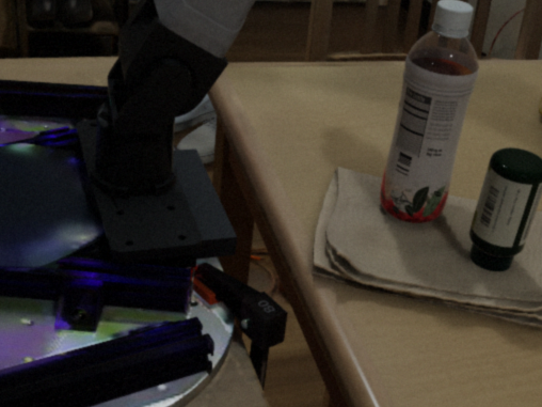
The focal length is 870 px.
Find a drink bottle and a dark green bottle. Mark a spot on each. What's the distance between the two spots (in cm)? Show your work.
Drink bottle: at (424, 185), depth ≈ 79.1 cm
Dark green bottle: at (500, 237), depth ≈ 74.6 cm
Offset in the image plane ≈ 7.6 cm
Depth offset = 79.1 − 74.6 = 4.5 cm
Straight-line distance = √(offset in the image plane² + depth offset²) = √(7.6² + 4.5²) = 8.8 cm
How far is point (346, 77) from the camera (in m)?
1.100
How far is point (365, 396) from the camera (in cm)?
65.0
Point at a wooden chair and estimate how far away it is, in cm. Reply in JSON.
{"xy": [318, 53], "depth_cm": 163.0}
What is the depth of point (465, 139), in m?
1.007
